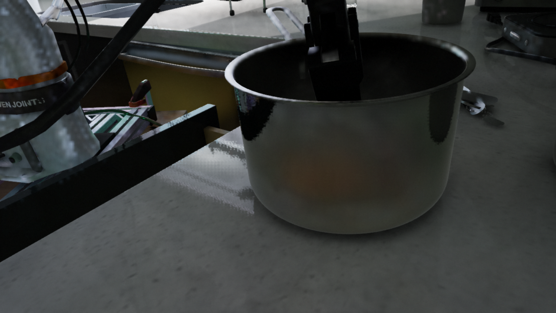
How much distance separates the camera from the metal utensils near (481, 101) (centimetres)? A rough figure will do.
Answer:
43cm.
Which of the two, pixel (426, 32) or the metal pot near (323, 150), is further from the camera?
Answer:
Pixel (426, 32).
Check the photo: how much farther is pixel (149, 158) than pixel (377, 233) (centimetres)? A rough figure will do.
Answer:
29cm.
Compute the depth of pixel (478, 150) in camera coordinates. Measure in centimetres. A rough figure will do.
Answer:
36cm.
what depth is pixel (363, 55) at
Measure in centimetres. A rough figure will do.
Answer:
36cm.
